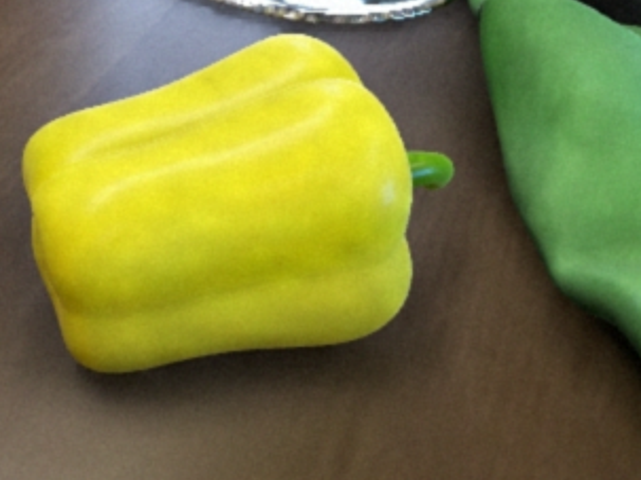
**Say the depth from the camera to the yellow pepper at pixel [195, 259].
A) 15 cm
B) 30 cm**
A

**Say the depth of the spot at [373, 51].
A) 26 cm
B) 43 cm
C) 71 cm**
A

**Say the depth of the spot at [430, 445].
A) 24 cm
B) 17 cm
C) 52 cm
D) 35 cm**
B

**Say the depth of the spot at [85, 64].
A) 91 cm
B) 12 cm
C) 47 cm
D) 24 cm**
D

